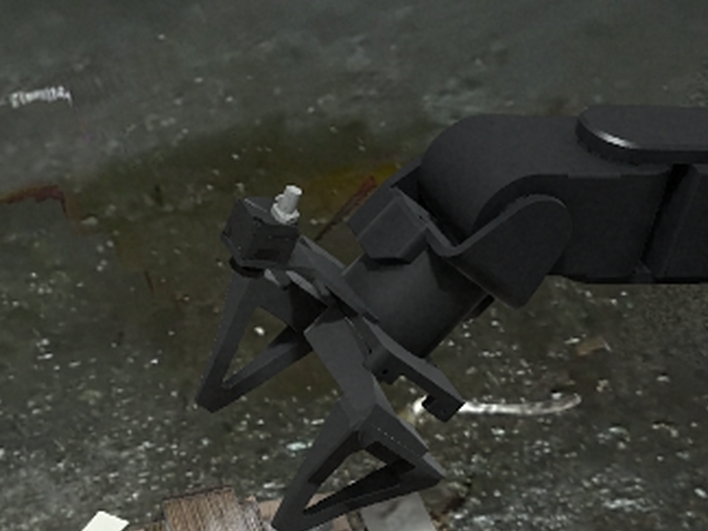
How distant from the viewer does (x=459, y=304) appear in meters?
1.08

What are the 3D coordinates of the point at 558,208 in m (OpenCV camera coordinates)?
(0.094, -0.026, 1.056)

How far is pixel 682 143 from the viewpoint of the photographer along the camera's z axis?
109.2cm

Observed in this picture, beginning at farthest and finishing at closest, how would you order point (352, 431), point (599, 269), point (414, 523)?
point (414, 523) > point (599, 269) > point (352, 431)

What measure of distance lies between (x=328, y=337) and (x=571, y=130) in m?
0.16

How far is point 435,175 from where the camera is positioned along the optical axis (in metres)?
1.08

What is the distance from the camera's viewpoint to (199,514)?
112.8 cm

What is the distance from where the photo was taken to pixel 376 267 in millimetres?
1075

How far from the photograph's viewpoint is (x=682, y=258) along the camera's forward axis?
1119 millimetres

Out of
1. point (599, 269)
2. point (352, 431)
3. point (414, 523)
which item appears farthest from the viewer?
point (414, 523)

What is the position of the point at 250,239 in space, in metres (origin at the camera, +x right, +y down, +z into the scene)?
(-0.046, -0.012, 1.025)

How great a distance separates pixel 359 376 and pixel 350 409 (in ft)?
0.06

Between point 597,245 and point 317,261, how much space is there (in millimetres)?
134

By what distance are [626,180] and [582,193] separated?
2.3 cm

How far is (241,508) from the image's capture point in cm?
114.5

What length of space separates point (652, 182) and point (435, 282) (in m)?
0.11

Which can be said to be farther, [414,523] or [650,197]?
[414,523]

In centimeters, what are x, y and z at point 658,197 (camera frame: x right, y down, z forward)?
(14.5, -3.2, 109.7)

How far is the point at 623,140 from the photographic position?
1.08m

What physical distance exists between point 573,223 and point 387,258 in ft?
0.29

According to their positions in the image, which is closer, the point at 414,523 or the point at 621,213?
the point at 621,213

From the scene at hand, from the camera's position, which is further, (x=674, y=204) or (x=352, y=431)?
(x=674, y=204)

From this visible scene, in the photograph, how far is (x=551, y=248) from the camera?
1.07 meters
